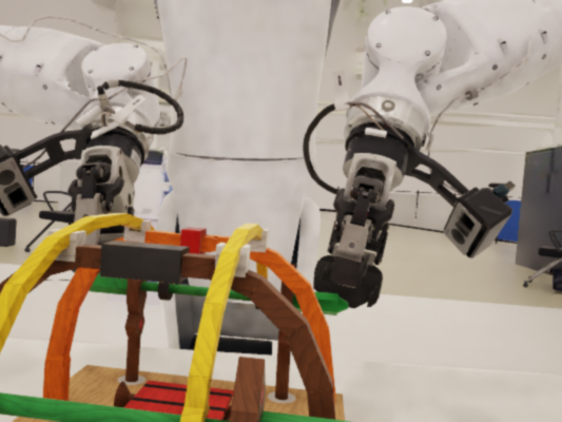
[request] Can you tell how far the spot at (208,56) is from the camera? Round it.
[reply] 27 inches
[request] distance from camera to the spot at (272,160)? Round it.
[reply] 28 inches
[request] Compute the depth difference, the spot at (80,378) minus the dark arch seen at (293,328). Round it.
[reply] 7 inches
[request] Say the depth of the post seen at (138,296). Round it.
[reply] 17 inches
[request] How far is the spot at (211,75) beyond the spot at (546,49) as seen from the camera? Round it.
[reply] 6 inches
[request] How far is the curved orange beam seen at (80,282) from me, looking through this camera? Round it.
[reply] 15 inches
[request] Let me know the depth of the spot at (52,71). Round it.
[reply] 23 inches
